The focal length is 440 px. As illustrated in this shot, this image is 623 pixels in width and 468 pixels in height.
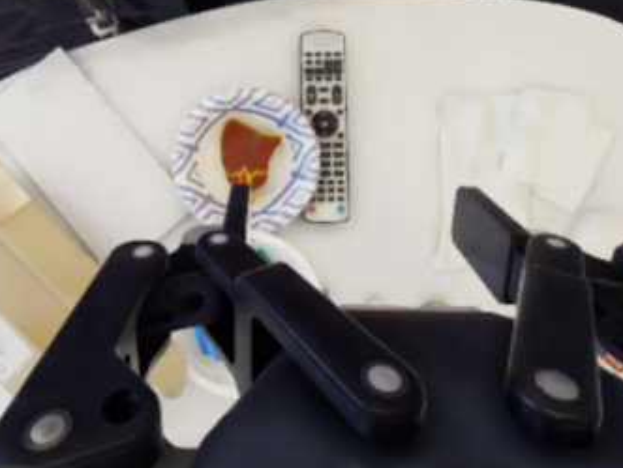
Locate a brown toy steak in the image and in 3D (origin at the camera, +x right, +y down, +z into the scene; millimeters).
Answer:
[252, 147], at (-67, -96, 453)

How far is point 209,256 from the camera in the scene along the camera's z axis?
10.9 centimetres

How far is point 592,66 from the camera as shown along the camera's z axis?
20.15 inches

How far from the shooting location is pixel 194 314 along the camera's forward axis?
0.116 metres

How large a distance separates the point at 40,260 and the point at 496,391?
41.2 centimetres

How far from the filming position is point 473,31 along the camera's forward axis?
1.590 ft

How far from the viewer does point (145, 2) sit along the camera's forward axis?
1.068 m

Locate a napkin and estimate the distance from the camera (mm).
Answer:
[571,155], 521 mm

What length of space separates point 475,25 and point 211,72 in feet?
1.007

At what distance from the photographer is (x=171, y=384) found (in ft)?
1.416

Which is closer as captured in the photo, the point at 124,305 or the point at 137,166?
the point at 124,305

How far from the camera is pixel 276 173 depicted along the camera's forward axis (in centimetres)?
47.9

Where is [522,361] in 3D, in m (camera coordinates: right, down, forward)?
(0.032, 0.018, 0.082)

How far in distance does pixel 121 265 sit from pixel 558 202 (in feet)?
1.742

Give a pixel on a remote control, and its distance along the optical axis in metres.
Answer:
(323, 94), 0.450 metres

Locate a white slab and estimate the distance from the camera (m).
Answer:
(104, 160), 0.443 m

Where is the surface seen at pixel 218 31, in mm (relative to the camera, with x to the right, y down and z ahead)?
(-107, -228, 442)

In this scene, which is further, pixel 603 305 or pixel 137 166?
pixel 137 166

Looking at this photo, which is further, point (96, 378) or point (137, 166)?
point (137, 166)

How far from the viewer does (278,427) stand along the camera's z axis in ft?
0.246

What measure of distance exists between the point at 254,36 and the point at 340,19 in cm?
10.0
